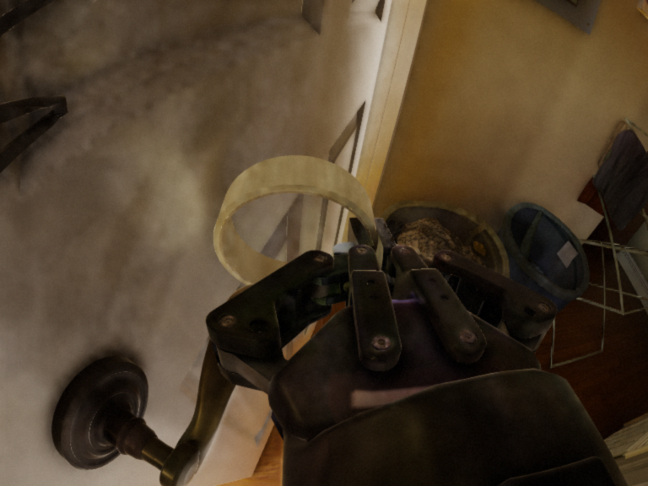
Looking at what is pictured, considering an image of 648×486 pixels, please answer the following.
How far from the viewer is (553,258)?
103.4 centimetres

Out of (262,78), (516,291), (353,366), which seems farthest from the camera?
(262,78)

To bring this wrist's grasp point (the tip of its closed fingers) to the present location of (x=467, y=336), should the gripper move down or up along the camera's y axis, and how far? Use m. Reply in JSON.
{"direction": "down", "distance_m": 0.031}

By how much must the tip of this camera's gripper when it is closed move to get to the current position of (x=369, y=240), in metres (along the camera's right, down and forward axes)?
(-0.002, 0.003, -0.031)

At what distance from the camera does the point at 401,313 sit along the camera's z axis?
94 mm

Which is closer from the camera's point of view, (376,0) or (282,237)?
(282,237)

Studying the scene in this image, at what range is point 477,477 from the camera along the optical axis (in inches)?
1.04

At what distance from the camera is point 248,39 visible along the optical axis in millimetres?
141

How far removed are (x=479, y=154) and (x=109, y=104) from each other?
1045mm

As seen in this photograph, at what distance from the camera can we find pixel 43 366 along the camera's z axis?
0.220ft

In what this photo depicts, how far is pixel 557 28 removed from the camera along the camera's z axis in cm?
53.1

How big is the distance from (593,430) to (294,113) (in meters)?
0.264

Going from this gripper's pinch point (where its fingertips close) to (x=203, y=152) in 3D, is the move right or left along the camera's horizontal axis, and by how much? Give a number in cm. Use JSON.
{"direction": "left", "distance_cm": 8.4}

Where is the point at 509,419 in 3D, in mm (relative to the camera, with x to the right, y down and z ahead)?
(27, 26, 33)

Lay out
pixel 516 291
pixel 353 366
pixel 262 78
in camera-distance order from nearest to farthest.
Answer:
pixel 353 366 → pixel 516 291 → pixel 262 78

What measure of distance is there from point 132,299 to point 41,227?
0.062m

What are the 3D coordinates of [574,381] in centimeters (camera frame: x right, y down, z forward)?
(123.6, 68.6, 100.3)

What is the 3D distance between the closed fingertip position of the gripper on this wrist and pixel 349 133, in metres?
0.427

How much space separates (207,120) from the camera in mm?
131

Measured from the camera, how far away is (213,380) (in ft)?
0.367

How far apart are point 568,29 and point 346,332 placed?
1.087 metres

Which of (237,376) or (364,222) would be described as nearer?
(237,376)

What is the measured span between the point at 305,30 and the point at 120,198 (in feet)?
0.651

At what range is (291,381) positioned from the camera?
0.230 feet

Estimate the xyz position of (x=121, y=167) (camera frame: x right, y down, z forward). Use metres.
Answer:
(-0.074, -0.028, 0.090)

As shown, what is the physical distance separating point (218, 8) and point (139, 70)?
0.055 metres
